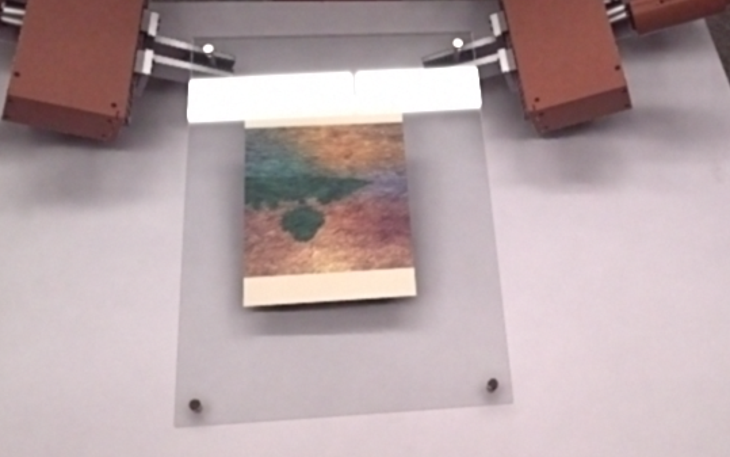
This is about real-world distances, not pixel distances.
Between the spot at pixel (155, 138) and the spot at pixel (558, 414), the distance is 41.9 cm.
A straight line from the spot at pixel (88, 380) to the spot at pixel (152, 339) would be 5.2 cm long.
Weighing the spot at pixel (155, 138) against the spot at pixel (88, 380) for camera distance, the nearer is the spot at pixel (88, 380).
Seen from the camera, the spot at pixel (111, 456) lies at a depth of 70.7 cm.
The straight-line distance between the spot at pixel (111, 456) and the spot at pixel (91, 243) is 18.1 cm.
